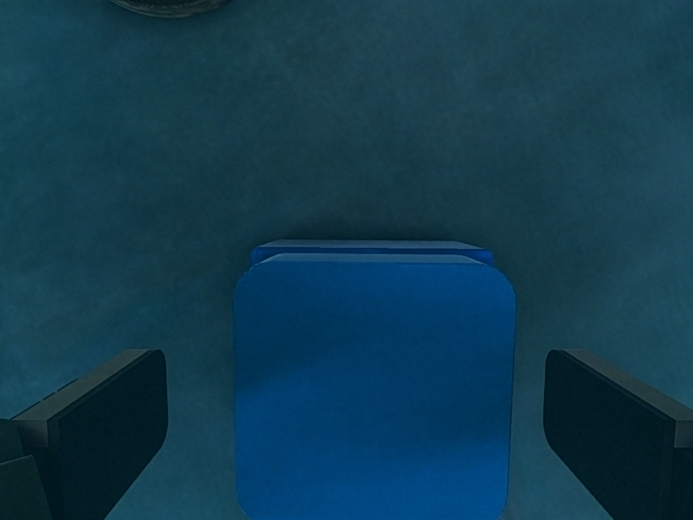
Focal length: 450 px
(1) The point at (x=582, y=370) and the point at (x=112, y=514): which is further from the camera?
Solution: I'd go with the point at (x=112, y=514).
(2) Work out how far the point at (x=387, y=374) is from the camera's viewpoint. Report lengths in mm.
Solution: Its depth is about 96 mm.
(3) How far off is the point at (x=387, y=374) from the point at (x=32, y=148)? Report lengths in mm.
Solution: That's roughly 142 mm.
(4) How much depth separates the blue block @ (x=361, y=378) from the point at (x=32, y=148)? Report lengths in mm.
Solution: It's 55 mm deeper.
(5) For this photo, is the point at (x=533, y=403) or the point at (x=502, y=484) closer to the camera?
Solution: The point at (x=502, y=484) is closer.
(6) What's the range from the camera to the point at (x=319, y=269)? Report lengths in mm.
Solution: About 94 mm from the camera.
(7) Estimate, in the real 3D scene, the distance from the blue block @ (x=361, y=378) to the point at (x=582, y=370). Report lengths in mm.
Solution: About 43 mm apart.
